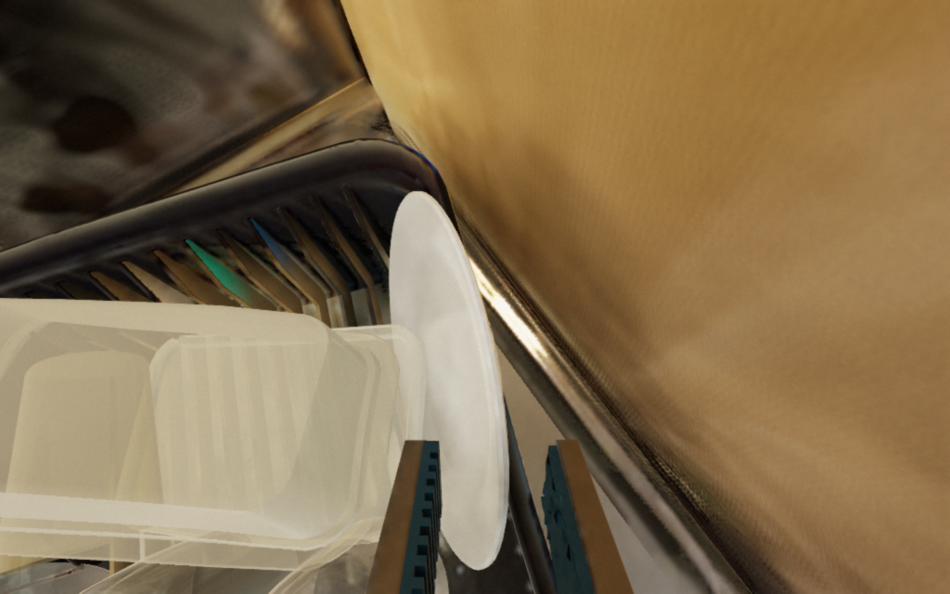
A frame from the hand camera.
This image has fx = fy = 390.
Lining up with the white plate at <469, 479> — what's the left/right and up/down move for the gripper? Reply in plain English. Answer: Aiming the tool tip at the white plate without moving forward requires 0.006 m left and 0.041 m down.
To aim at the point at <263, 269>, where should the TCP go, across and up or down? Reply in plain English. Answer: Relative to where the gripper currently aims, the point at <263, 269> lies 0.125 m left and 0.012 m up.
how far left or right do the fingers have to go to be in line with the translucent plastic container @ <188, 409>
Reply in plain English. Answer: The arm's lateral step to align the jaws with the translucent plastic container @ <188, 409> is 0.104 m left.
